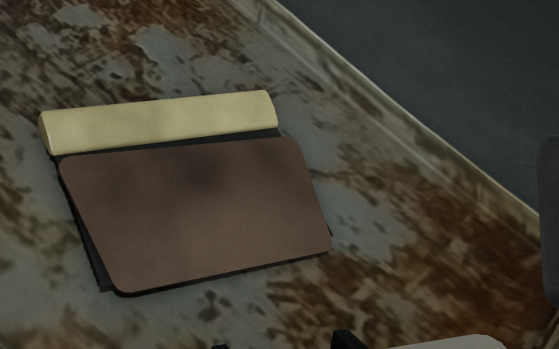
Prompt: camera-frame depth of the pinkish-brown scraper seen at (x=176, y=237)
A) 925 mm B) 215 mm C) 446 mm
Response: C

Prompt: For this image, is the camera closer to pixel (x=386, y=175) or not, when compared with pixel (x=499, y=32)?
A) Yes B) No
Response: A

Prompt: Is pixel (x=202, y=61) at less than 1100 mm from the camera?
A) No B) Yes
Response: B

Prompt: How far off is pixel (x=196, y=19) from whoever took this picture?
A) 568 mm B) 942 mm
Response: A

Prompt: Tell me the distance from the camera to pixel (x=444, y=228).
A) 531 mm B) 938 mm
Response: A

